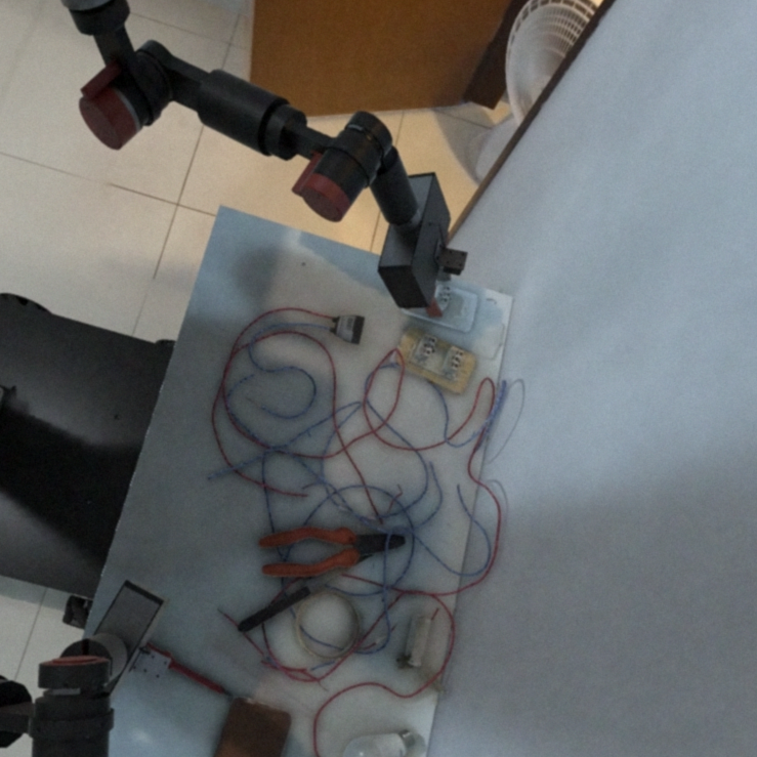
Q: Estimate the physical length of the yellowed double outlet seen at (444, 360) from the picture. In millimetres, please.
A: 115
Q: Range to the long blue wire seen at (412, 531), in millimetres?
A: 829
